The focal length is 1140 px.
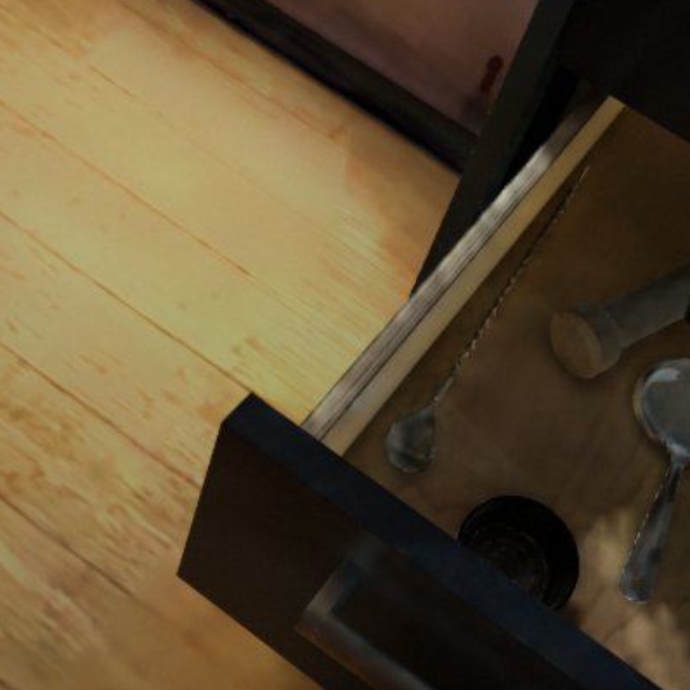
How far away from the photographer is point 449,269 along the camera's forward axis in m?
0.588

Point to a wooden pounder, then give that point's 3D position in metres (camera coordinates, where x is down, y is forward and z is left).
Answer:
(638, 312), at (-0.019, 0.670, -0.174)

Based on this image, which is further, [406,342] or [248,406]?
[406,342]

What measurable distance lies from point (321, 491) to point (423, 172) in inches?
46.89

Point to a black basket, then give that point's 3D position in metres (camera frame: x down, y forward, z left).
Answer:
[526, 515], at (0.089, 0.600, -0.095)

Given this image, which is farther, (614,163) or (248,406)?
(614,163)

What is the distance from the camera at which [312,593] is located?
20.81 inches

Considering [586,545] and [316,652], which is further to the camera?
[586,545]

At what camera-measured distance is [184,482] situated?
4.132ft

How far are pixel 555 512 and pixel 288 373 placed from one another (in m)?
0.772

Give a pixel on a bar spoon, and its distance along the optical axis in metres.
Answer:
(404, 437), 0.622 metres

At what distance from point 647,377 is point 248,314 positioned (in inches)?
30.95

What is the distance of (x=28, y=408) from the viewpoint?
49.94 inches

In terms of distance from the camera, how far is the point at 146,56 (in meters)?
1.622

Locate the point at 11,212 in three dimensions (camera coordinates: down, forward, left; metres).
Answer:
(-0.164, 1.413, 0.410)

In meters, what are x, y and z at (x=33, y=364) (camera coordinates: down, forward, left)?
(0.021, 1.300, 0.348)

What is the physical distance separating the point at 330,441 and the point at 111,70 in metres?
1.180

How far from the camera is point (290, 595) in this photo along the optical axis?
543 millimetres

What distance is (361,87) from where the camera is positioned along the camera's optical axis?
5.499 ft

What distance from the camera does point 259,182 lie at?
5.027 feet
